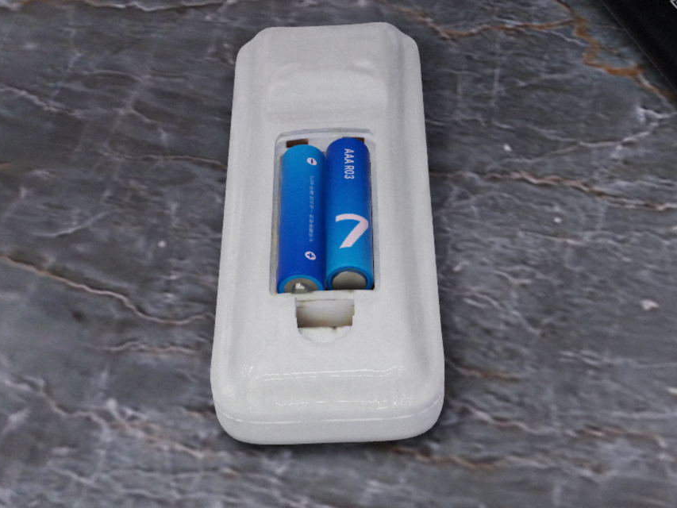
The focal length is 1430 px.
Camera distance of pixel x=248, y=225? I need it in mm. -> 326mm.
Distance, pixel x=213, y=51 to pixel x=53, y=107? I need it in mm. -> 48mm.
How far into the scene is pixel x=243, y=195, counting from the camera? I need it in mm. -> 337mm.
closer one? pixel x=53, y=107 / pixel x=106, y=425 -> Pixel x=106, y=425.
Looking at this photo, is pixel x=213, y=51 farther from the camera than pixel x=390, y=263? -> Yes.
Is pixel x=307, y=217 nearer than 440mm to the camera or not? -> Yes.
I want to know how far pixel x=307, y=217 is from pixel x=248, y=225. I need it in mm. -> 17mm.
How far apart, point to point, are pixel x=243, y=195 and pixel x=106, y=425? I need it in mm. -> 64mm.
